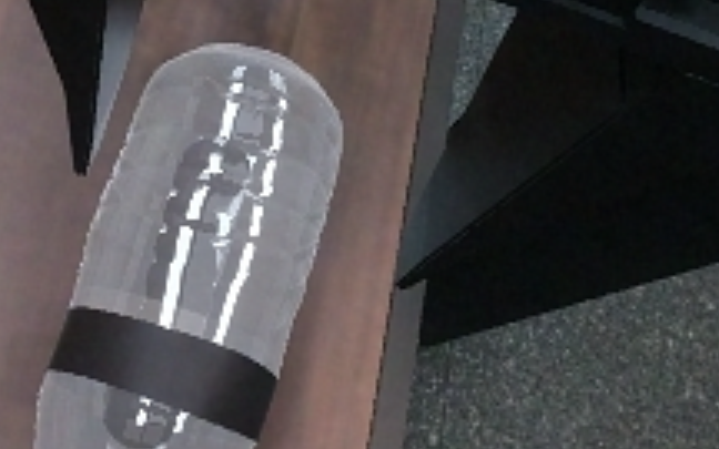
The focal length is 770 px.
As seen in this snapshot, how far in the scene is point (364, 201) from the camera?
270 mm

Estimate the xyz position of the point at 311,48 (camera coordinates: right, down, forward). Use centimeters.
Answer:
(-1.9, -6.4, 28.1)

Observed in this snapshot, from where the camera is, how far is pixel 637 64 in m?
0.131

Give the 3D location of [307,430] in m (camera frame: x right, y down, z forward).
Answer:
(-0.018, 0.064, 0.241)

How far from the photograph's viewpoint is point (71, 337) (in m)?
0.182

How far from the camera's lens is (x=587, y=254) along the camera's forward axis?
25.41 inches

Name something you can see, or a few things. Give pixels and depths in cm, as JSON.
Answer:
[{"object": "clear bottle", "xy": [198, 410], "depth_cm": 17.4}]

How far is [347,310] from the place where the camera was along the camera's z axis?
25.7 centimetres

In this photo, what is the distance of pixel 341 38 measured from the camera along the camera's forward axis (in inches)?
11.27

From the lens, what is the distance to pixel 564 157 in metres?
0.139

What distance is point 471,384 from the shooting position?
104.4cm
